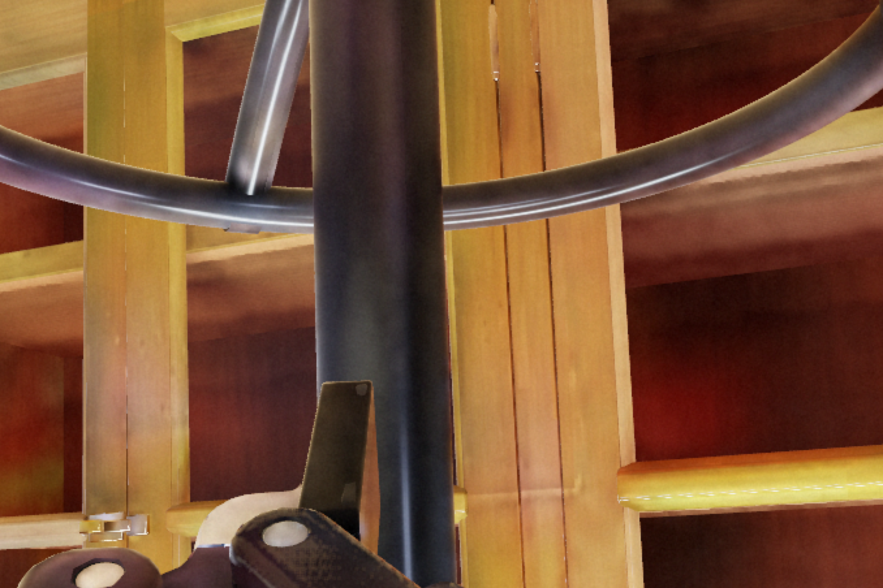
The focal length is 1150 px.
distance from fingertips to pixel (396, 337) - 14.5 cm.
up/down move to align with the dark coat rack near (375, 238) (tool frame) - Down 2.2 cm.
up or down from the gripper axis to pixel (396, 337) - Down.
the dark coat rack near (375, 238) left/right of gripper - Left.
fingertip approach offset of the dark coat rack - 14.7 cm.
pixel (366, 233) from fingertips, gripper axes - Left 4.7 cm; down 2.1 cm; forward 14.8 cm.
